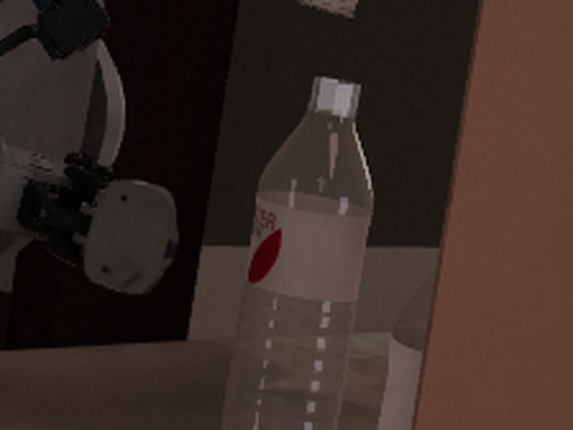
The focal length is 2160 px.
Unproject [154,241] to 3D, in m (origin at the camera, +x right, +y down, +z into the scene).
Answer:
(-0.070, 0.014, 1.147)

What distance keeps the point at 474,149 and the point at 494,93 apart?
2.1 centimetres

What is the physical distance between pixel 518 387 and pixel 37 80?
0.642 metres

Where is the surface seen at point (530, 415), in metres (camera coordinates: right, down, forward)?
(0.090, 0.074, 0.800)

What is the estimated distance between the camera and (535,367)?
79.7cm

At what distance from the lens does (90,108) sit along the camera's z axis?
1.485 metres

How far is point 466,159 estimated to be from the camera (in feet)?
2.551

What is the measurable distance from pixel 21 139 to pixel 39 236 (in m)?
0.210

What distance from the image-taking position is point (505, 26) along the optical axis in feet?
2.537

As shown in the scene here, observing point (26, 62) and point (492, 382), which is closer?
point (492, 382)

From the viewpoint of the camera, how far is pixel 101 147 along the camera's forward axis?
4.844 ft

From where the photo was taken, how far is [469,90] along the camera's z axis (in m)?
0.774

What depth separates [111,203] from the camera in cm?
114.3

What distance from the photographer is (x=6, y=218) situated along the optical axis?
116.7 cm

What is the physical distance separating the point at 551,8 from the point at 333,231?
17.18 inches

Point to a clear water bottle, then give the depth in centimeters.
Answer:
(269, 349), 121.0 centimeters
